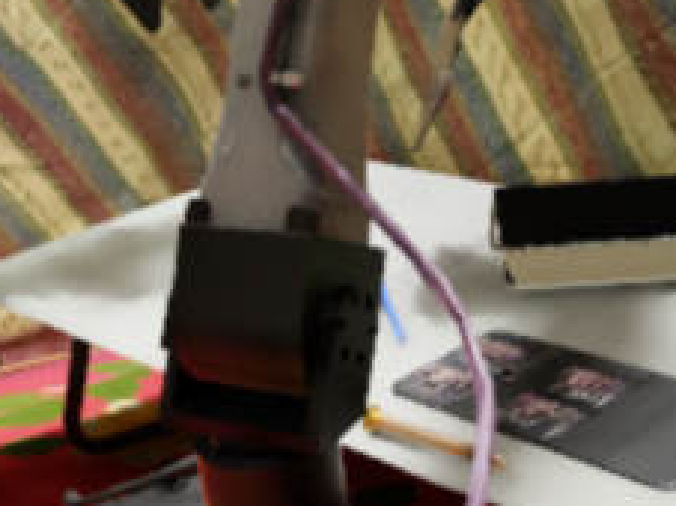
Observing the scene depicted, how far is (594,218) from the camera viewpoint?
839 mm

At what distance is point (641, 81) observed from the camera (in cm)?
98.9

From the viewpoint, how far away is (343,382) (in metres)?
0.51

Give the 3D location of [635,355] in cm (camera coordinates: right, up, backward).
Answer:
(18.1, -6.2, -74.9)

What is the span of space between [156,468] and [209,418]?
58.9 centimetres

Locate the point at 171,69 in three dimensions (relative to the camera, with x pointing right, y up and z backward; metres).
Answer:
(-0.179, 0.196, -1.374)

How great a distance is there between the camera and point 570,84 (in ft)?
3.46

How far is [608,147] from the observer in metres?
1.02

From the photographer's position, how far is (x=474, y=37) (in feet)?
3.67

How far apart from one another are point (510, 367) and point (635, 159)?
33.6 centimetres

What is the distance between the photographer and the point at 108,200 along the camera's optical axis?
1.37 m

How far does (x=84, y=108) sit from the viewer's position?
1.33 m
